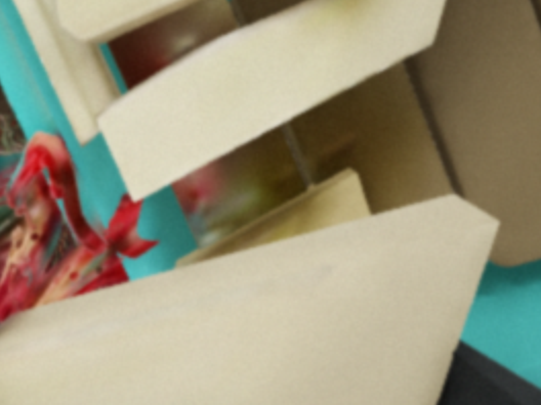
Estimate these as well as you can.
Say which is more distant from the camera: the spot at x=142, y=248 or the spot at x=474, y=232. the spot at x=142, y=248
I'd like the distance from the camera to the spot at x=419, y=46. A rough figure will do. ~0.15 m
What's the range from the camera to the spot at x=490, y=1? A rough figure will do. ~0.19 m
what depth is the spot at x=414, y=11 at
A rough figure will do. ~0.15 m
